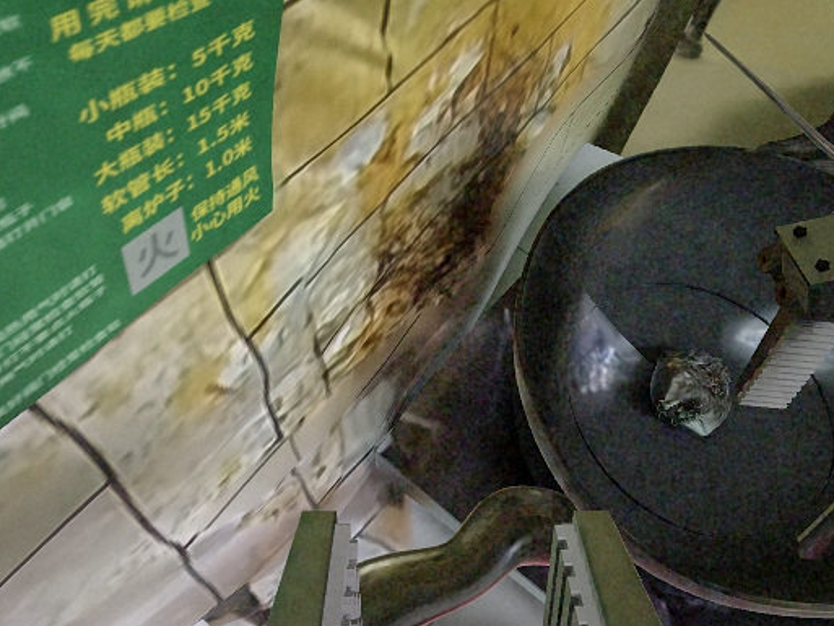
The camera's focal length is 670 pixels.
> Should the TCP slide left or right to align with the long thin rod?
Easy: right.
> What's the straight-line gap from fingertip to the steel wool scourer? Use inches. No need to be exact.
It's 14 in.
> Tell me whether the jaws would still fall short of point <797, 342> once pushed 10 in along their axis.
no
> displacement to point <103, 80>, fingertip origin, gripper axes
Use inches. No need to be exact.
To get to point <103, 80>: 3 in to the left, 2 in up and 4 in forward.
